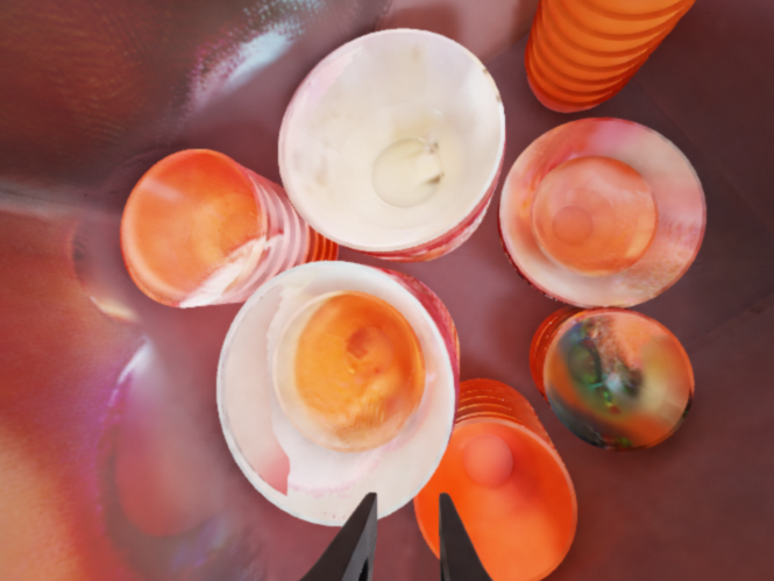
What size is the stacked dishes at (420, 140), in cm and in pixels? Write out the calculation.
True size ≈ 16.7 cm
Edges: (279, 140), (504, 140)
Size in pixels = 504 - 279 = 225 px
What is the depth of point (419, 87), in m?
0.245
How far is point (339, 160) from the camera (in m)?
0.261
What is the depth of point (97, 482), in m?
0.143
